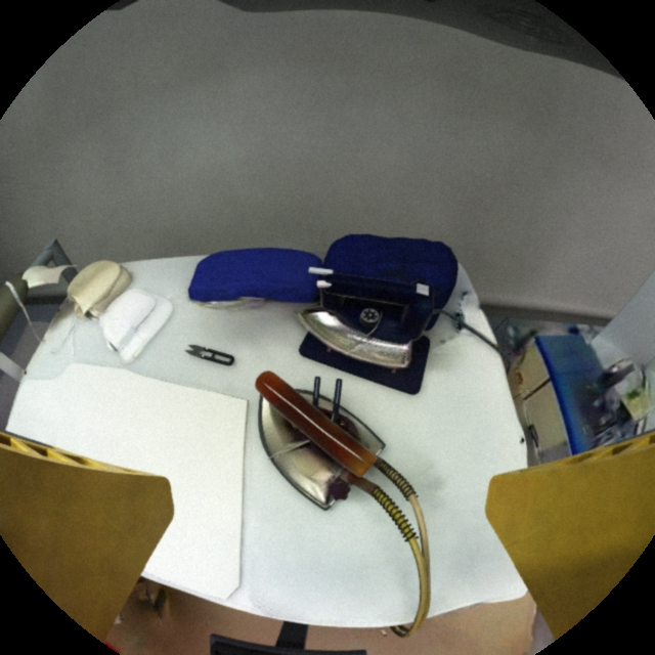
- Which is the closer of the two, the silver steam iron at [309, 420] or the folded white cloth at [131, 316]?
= silver steam iron
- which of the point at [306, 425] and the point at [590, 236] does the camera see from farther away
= point at [590, 236]
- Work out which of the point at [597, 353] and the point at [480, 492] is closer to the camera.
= point at [480, 492]
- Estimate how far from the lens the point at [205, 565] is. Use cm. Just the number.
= 22.8
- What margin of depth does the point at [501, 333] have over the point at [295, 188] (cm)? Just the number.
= 46.6
